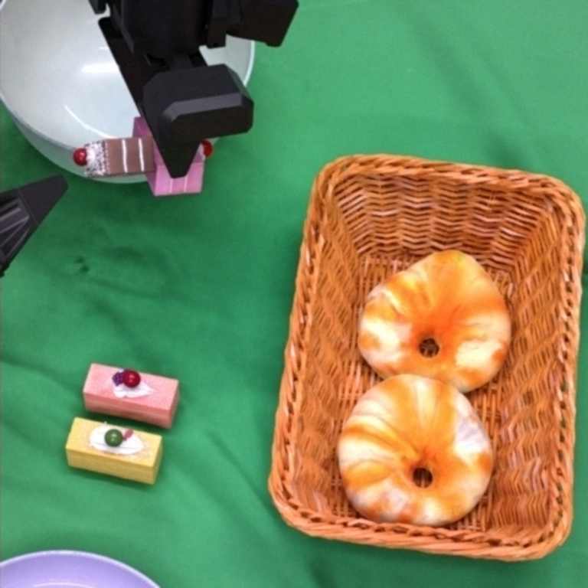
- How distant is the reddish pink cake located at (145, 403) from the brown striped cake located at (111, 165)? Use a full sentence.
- distance from the brown striped cake located at (111, 165) to the reddish pink cake located at (145, 403) is roughly 0.6 feet
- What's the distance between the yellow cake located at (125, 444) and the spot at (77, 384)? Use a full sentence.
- The vector from the yellow cake located at (125, 444) to the spot at (77, 384) has a length of 0.3 feet.
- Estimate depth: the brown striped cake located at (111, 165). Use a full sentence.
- The range from the camera to the brown striped cake located at (111, 165) is 3.9 feet.
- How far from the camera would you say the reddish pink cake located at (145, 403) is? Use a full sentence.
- Along the camera's viewing axis, the reddish pink cake located at (145, 403) is 4.1 feet out.
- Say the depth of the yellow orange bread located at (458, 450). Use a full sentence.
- The range from the camera to the yellow orange bread located at (458, 450) is 4.0 feet.
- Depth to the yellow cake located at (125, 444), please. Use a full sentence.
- As far as I can tell, the yellow cake located at (125, 444) is 4.1 feet from the camera.
